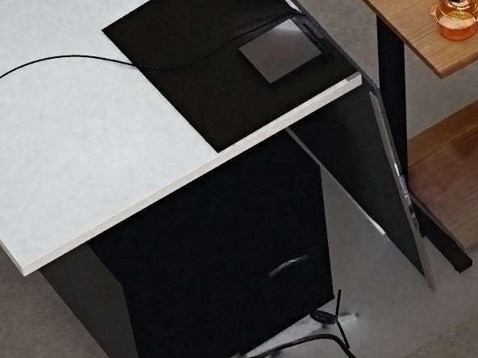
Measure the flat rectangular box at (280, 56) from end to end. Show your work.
True span ≈ 14.0 cm
Edges: (256, 70), (317, 36)
Span in the image = sqrt((317 - 256)^2 + (70 - 36)^2) = 70 px
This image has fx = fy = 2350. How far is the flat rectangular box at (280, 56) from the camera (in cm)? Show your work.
Distance = focal length * true span / span in the image = 2350 * 14.0 / 70 = 470.0 cm
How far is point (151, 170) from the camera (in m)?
4.368
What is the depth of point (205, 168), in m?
4.369
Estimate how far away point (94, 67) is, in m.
4.547
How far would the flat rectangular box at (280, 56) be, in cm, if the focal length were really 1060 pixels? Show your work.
Distance = focal length * true span / span in the image = 1060 * 14.0 / 70 = 212.0 cm
